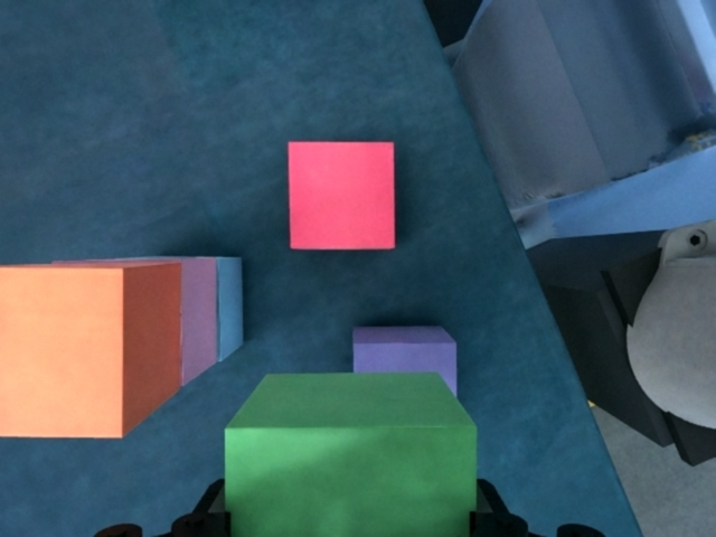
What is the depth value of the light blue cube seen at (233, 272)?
That's 38 cm.

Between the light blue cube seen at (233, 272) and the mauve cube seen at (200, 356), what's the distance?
approx 9 cm

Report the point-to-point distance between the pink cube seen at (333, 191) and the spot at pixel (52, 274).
About 18 cm.

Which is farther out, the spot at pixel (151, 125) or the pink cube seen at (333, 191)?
It would be the spot at pixel (151, 125).

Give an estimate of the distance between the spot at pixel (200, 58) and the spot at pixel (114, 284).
approx 27 cm

